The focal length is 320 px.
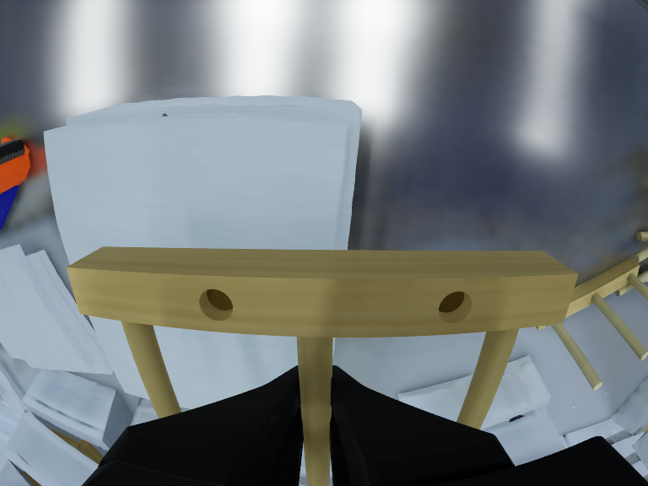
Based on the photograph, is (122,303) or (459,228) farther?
(459,228)

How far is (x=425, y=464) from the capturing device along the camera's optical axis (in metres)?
0.029

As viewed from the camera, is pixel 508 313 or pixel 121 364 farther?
pixel 121 364

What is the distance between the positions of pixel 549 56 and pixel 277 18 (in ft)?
0.569

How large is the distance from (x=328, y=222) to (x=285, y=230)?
0.018 meters

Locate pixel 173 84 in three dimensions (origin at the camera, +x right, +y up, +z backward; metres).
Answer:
(-0.092, 0.096, -0.161)

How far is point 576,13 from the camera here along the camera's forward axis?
125mm

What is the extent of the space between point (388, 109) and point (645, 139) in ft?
0.787

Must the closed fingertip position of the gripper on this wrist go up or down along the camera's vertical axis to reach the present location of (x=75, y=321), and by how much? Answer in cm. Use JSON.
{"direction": "down", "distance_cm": 2.8}

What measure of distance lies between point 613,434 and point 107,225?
850 mm

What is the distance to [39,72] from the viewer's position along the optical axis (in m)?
0.145

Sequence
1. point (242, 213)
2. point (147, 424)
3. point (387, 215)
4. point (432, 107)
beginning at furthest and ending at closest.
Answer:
point (387, 215)
point (432, 107)
point (242, 213)
point (147, 424)

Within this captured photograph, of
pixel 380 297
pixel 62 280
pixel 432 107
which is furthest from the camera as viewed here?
pixel 62 280

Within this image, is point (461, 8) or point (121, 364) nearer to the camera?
point (461, 8)

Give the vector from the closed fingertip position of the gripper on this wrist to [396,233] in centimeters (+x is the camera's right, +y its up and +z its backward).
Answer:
(5.1, 5.5, -10.3)

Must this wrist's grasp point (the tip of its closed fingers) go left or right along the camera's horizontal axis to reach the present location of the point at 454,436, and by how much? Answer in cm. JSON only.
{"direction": "right", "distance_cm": 2.0}

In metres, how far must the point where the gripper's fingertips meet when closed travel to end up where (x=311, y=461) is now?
0.029

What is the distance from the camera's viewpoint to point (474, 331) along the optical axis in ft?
0.221

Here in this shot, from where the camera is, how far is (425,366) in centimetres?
27.2

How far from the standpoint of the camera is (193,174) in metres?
0.118

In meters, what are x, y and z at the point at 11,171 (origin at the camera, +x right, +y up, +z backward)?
(-0.246, 0.056, -0.157)

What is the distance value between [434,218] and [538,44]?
14.1 cm

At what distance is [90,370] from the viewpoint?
0.268m

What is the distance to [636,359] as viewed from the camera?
0.999 feet

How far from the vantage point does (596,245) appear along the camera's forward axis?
209mm

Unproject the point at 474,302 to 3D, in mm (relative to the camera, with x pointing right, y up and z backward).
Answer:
(34, -13, -65)

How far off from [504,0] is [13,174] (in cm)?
37.1
